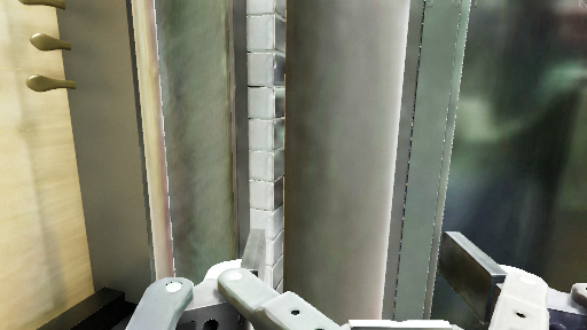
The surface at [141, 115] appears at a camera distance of 235 millimetres.
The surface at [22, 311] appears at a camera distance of 773 millimetres.
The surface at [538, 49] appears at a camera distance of 413 millimetres.
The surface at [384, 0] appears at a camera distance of 177 millimetres.
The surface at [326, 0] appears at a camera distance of 166 millimetres.
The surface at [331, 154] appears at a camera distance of 185 millimetres.
